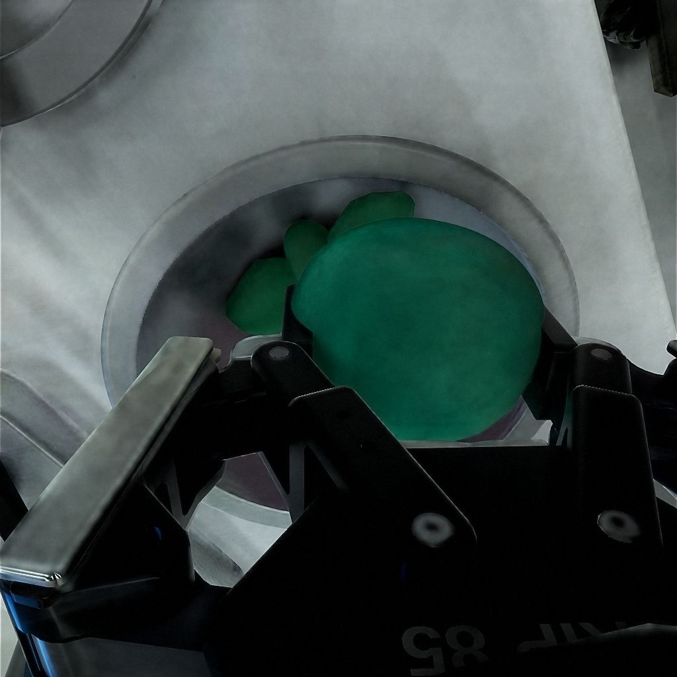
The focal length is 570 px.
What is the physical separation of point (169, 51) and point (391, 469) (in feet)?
0.390

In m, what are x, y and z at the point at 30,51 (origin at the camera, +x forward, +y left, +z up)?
(0.130, 0.070, 0.065)

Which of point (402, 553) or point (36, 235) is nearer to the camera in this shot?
point (402, 553)

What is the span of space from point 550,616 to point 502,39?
0.452 ft

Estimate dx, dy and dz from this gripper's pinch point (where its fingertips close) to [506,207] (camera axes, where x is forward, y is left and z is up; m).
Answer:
(0.000, -0.031, 0.031)

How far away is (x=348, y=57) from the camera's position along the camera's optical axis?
0.486 ft

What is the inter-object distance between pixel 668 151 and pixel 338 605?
69.7 centimetres

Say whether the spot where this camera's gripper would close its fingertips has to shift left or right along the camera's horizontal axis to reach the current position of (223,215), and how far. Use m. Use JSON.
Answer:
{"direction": "left", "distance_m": 0.053}

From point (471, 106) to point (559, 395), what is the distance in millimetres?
82

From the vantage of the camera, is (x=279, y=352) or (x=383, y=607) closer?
(x=383, y=607)

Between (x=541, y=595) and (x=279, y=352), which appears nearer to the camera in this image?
(x=541, y=595)

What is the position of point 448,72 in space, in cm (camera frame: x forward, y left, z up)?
(15.2, -2.9, 7.1)

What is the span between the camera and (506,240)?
0.194 meters

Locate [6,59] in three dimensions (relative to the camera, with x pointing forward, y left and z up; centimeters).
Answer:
(13.1, 7.6, 6.4)

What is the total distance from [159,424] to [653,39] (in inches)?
22.57

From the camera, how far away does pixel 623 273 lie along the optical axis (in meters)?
0.192

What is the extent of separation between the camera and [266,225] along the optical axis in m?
0.224

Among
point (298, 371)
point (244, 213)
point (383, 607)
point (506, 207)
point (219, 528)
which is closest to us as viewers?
point (383, 607)

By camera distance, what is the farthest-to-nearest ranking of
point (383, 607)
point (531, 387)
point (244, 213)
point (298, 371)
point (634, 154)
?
point (634, 154), point (244, 213), point (531, 387), point (298, 371), point (383, 607)

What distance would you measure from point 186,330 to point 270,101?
0.105 m

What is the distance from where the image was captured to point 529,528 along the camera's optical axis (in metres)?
0.085

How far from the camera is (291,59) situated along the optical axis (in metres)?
0.147

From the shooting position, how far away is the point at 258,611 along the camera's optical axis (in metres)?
0.072

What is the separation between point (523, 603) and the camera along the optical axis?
2.90 inches

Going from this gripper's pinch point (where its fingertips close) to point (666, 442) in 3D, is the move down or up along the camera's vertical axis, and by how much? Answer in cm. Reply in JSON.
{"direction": "down", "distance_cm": 3.2}

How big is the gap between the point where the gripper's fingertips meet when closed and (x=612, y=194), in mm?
73

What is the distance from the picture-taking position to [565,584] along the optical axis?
76 millimetres
